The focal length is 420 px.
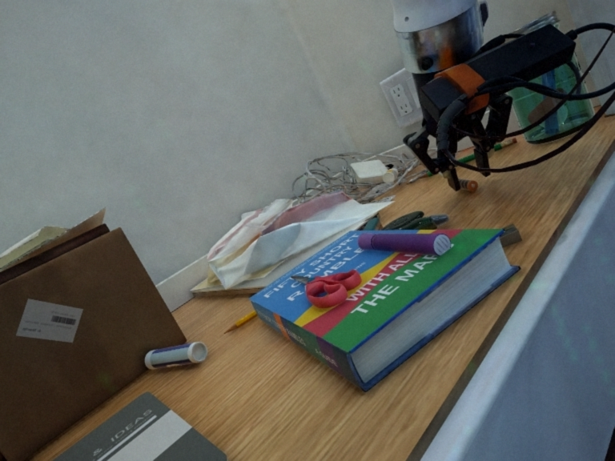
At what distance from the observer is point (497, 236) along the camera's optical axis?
0.313 m

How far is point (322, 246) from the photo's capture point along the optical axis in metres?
0.600

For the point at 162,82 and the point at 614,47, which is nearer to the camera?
the point at 614,47

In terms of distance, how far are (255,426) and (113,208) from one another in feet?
1.822

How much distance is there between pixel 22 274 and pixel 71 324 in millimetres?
73

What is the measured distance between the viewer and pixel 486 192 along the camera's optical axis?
0.540m

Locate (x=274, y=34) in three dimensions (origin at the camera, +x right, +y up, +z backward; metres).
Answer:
(-0.080, 0.473, -1.003)

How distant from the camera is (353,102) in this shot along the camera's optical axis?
3.389 feet

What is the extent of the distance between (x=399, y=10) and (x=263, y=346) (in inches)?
14.60

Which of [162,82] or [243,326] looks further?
[162,82]

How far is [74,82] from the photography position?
0.716 meters

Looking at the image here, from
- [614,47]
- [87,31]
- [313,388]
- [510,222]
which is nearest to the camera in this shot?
[313,388]

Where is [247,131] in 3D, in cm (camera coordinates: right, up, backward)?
(-13.1, 21.7, -91.8)

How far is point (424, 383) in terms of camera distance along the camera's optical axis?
9.91 inches

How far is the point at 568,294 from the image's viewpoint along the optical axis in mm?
307

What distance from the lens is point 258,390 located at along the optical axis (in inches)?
13.29

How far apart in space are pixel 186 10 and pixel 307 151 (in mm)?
394
